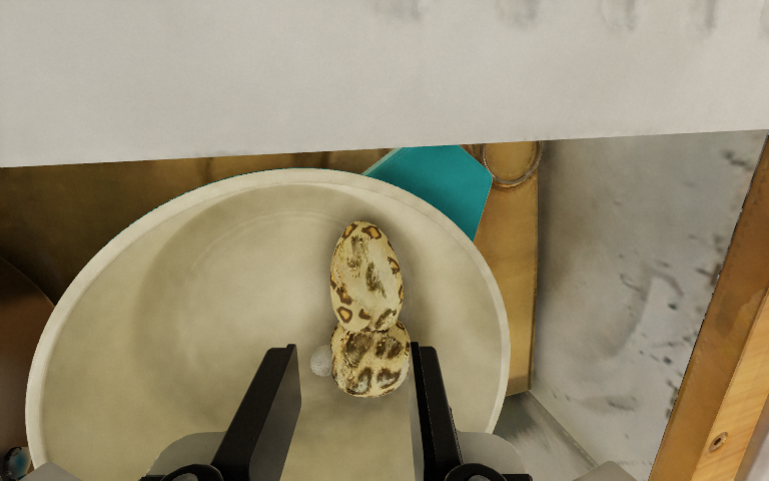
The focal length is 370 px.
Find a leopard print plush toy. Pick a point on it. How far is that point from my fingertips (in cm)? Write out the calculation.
Where the fingertips would meet: at (353, 373), depth ≈ 10.7 cm
Leopard print plush toy: at (380, 342), depth ≈ 13.8 cm
Forward = object depth − fingertip depth = 13.8 − 10.7 = 3.1 cm
Right of the fingertips ≈ 0.7 cm
Down from the fingertips ≈ 0.0 cm
Total distance = √(forward² + right² + down²) = √(3.1² + 0.7² + 0.0²) = 3.2 cm
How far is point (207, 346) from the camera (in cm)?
14.6
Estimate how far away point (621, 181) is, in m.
0.139
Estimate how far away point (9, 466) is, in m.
0.086
